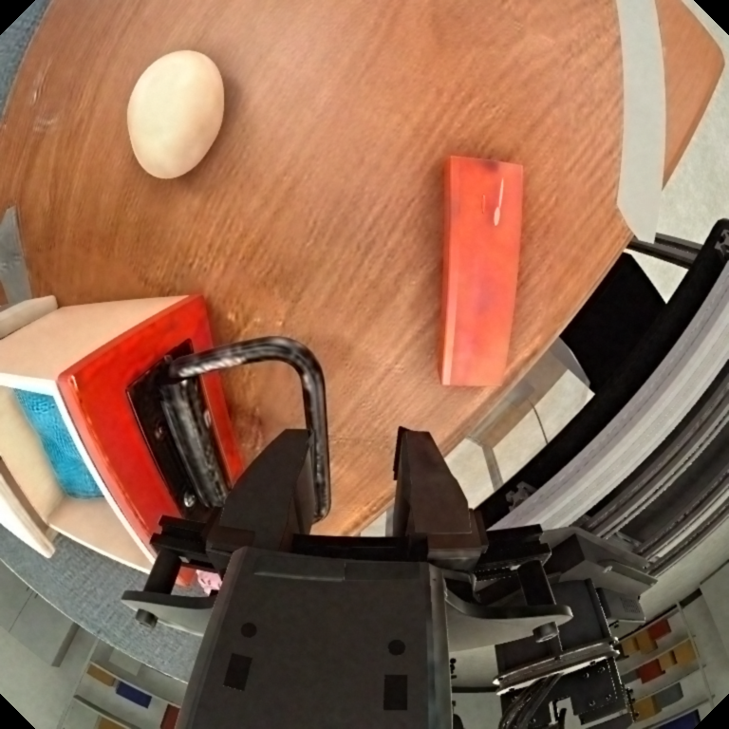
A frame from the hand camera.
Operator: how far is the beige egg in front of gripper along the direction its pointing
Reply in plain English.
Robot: Estimated 2.6 centimetres.
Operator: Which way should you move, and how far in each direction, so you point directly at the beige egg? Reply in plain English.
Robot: Translate 6.0 centimetres left and 12.2 centimetres up.
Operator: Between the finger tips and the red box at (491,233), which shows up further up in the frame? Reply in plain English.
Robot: The red box at (491,233) is further up in the frame.
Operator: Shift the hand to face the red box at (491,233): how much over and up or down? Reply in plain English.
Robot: Slide 4.9 centimetres right and 6.7 centimetres up.
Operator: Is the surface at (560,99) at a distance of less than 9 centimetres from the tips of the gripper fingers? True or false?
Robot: false
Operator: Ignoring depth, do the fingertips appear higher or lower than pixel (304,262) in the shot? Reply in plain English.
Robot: The fingertips are lower in the shot.
